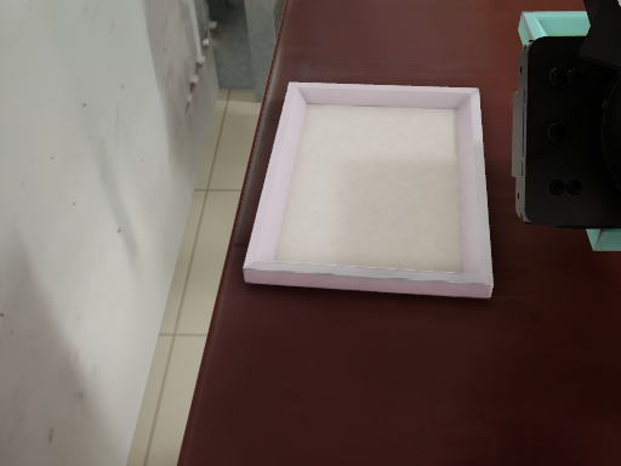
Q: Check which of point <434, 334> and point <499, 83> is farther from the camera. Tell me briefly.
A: Farther: point <499, 83>
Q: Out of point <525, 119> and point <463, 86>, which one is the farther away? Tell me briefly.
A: point <463, 86>
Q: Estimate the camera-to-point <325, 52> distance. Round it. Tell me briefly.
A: 57 centimeters or so.
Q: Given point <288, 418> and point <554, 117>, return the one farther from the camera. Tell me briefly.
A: Point <288, 418>, I'd say.
